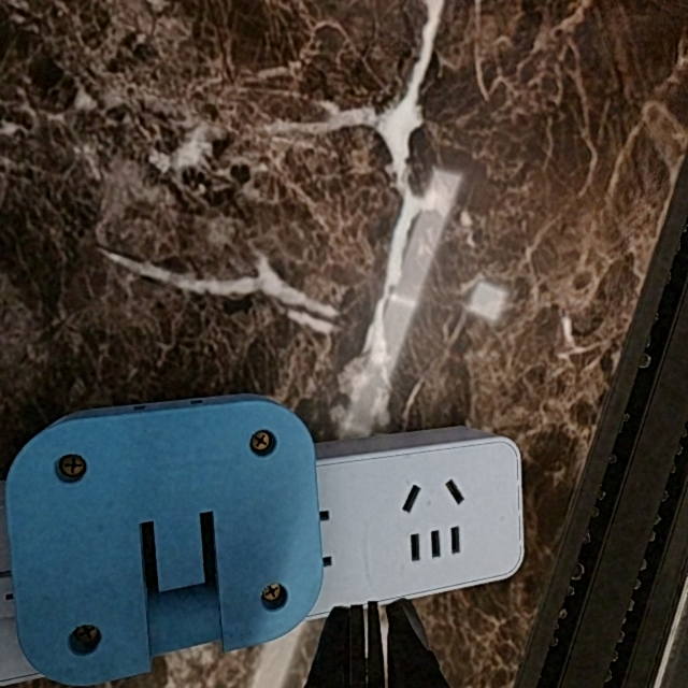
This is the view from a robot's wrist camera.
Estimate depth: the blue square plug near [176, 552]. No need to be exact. About 12 cm
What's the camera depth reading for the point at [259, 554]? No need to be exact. About 12 cm
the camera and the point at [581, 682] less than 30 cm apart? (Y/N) Y
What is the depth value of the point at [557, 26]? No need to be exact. About 19 cm
